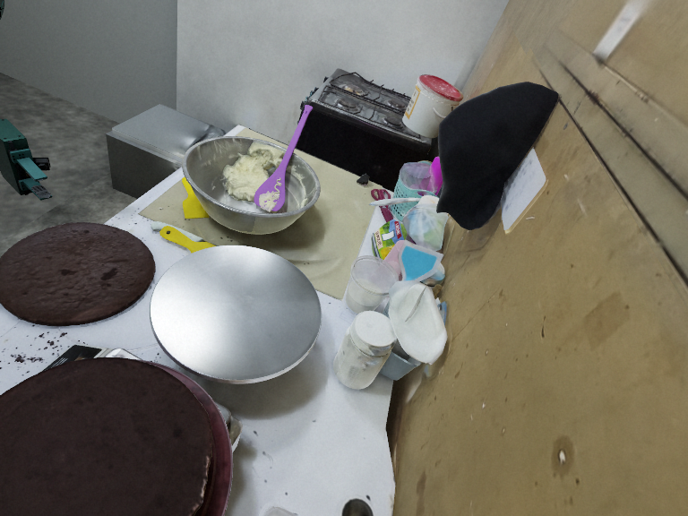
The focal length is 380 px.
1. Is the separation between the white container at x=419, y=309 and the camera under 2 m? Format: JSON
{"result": true}
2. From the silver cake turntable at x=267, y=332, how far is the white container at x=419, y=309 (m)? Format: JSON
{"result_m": 0.292}
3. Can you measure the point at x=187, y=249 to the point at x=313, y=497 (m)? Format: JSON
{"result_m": 0.594}
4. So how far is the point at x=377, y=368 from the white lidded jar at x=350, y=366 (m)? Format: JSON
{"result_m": 0.052}
